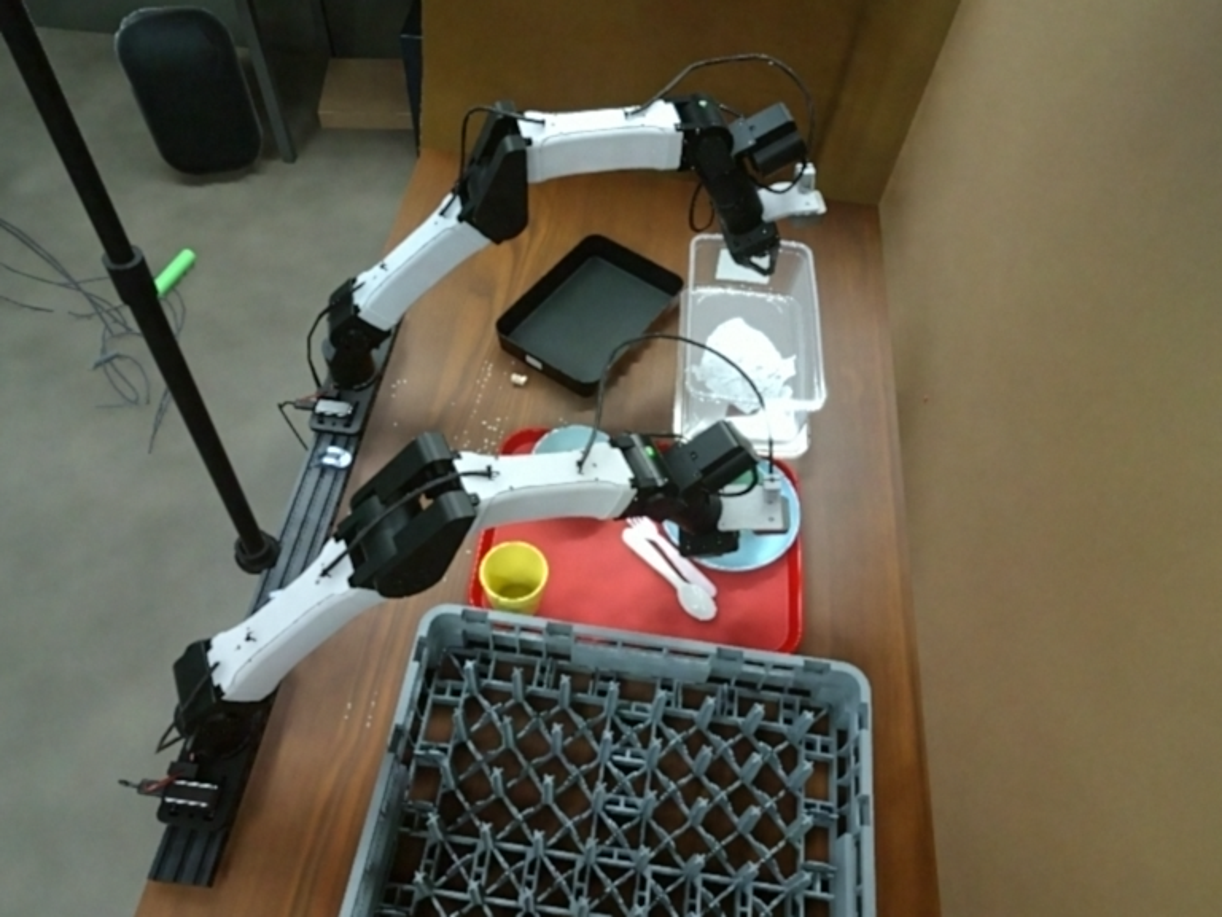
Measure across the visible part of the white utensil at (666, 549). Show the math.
Real size ~ 13.7 cm
Opposite edges: (639, 523), (713, 596)
Size in pixels = sqrt((713 - 639)**2 + (596 - 523)**2) = 104 px
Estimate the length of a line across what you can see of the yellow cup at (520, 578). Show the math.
Real size ~ 7.9 cm
Opposite edges: (480, 572), (543, 582)
Size in pixels = sqrt((543 - 480)**2 + (582 - 572)**2) = 64 px
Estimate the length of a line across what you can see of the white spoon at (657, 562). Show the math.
Real size ~ 16.0 cm
Opposite edges: (625, 530), (712, 617)
Size in pixels = sqrt((712 - 625)**2 + (617 - 530)**2) = 123 px
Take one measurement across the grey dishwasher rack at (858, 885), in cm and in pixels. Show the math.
Real size ~ 51.6 cm
Opposite edges: (381, 760), (871, 760)
Size in pixels = 871 - 381 = 490 px
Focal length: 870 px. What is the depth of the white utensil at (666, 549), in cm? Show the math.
Depth = focal length * real size / size in pixels = 870 * 13.7 / 104 = 114.6 cm
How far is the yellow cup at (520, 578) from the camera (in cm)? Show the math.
Depth = focal length * real size / size in pixels = 870 * 7.9 / 64 = 107.4 cm
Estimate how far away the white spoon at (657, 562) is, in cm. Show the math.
Depth = focal length * real size / size in pixels = 870 * 16.0 / 123 = 113.2 cm
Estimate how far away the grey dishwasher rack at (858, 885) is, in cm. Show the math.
Depth = focal length * real size / size in pixels = 870 * 51.6 / 490 = 91.6 cm
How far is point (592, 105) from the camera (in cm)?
145.1
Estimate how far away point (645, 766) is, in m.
0.95
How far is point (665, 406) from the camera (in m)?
1.26
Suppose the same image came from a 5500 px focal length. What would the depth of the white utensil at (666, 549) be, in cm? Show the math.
Depth = focal length * real size / size in pixels = 5500 * 13.7 / 104 = 724.5 cm
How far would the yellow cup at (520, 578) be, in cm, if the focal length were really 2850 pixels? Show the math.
Depth = focal length * real size / size in pixels = 2850 * 7.9 / 64 = 351.8 cm
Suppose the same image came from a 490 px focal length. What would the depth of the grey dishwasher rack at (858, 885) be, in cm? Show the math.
Depth = focal length * real size / size in pixels = 490 * 51.6 / 490 = 51.6 cm
